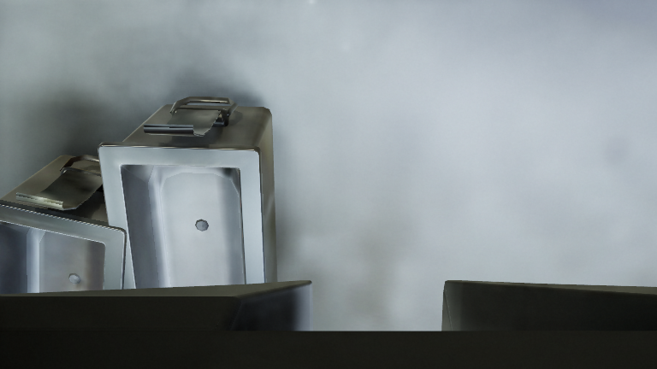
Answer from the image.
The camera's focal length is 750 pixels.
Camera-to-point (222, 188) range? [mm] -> Looks like 165 millimeters.
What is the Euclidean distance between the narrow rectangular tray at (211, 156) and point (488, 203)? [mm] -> 81 millimeters
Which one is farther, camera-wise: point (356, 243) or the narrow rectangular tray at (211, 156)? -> Point (356, 243) sits farther back.
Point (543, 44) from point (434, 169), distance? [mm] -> It's about 40 millimeters.
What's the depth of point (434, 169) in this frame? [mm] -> The depth is 189 millimeters.
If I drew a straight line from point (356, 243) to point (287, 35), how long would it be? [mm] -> Roughly 60 millimeters.
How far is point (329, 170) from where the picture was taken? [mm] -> Close to 190 millimeters.
